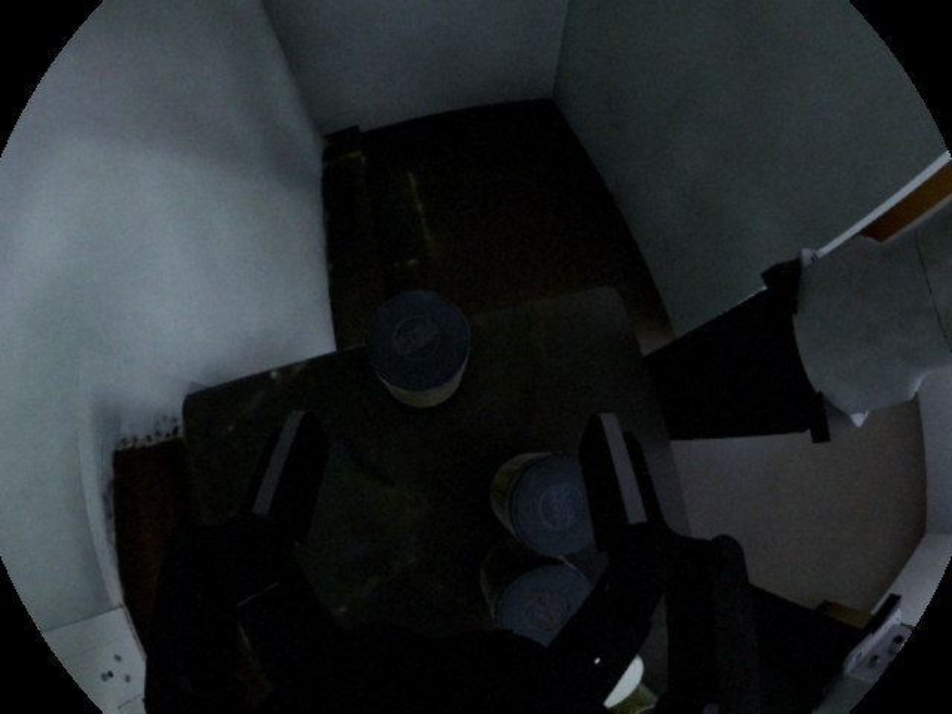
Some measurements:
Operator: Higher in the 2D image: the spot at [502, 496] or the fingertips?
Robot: the fingertips
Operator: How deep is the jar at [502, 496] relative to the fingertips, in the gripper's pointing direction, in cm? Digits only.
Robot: 7.3
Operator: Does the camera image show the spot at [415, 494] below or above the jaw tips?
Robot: below
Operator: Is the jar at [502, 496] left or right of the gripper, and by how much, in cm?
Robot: right: 3.1
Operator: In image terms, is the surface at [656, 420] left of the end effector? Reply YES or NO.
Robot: NO
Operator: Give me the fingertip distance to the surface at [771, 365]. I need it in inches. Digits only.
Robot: 12.9
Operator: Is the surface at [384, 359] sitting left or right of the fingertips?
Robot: left
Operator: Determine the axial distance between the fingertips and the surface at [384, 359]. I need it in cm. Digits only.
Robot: 14.1
